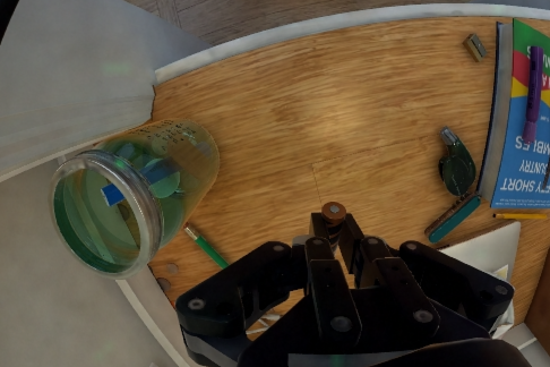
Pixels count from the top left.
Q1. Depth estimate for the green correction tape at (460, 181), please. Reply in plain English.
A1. 28.7cm or so.

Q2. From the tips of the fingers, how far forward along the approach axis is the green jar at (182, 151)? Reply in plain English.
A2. 4.9cm from the fingertips.

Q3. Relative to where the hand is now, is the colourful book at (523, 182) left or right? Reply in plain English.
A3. That's right.

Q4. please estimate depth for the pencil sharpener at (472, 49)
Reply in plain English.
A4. It's about 23.9cm away.

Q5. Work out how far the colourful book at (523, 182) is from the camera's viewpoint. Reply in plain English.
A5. Roughly 27.1cm.

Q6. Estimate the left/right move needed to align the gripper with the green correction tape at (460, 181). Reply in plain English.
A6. 17.9cm to the right, more or less.

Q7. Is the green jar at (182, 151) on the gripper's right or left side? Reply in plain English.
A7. Pretty sure it's left.

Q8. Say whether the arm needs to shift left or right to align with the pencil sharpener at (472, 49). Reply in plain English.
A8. Right.

